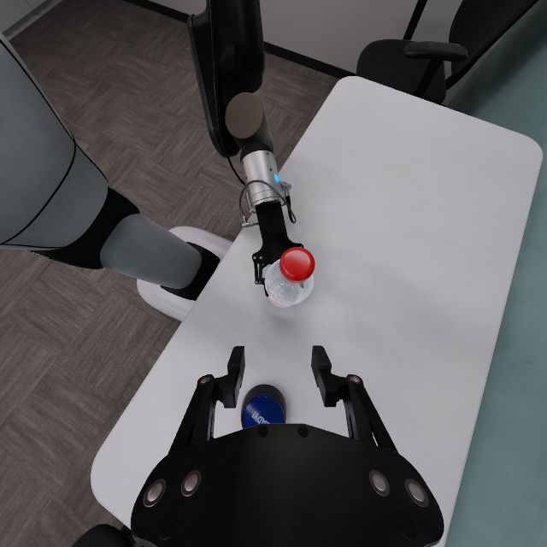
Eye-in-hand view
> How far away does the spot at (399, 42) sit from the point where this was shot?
About 947 millimeters from the camera.
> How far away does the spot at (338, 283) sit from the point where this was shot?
About 376 millimeters from the camera.
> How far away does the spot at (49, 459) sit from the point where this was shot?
About 933 millimeters from the camera.
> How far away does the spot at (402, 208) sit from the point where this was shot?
About 415 millimeters from the camera.
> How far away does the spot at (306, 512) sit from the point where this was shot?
About 47 millimeters from the camera.
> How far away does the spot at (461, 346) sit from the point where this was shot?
About 343 millimeters from the camera.
